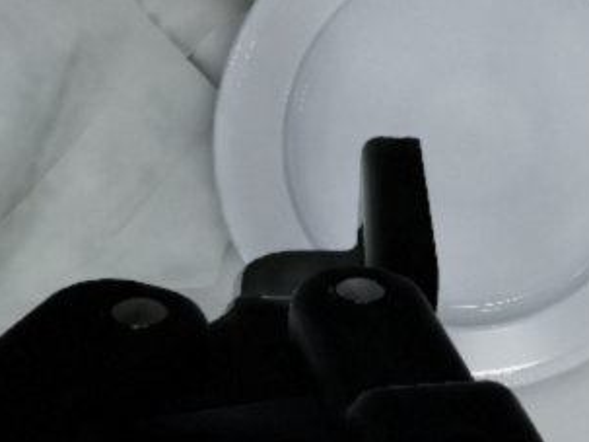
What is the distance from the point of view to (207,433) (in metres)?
0.117

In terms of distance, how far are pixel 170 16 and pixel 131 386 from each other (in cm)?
40.2

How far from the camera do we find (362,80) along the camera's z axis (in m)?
0.513

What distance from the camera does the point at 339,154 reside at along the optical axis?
0.519 m

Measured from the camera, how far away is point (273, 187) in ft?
1.684

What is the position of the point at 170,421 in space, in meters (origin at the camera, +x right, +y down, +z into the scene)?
(-0.010, 0.016, 0.115)

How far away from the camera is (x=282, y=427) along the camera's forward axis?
0.119 meters

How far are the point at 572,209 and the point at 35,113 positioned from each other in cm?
20.0

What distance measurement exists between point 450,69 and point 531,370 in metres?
0.118

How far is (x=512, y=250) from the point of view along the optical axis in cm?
53.2

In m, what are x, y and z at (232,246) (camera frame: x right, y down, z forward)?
(-0.023, 0.009, 0.526)

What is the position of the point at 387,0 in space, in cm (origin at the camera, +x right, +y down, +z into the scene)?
(3.3, -7.9, 50.7)

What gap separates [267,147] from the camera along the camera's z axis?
509 millimetres

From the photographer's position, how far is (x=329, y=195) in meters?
0.522

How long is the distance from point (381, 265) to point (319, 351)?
0.067 feet

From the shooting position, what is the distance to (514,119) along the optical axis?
0.521 metres
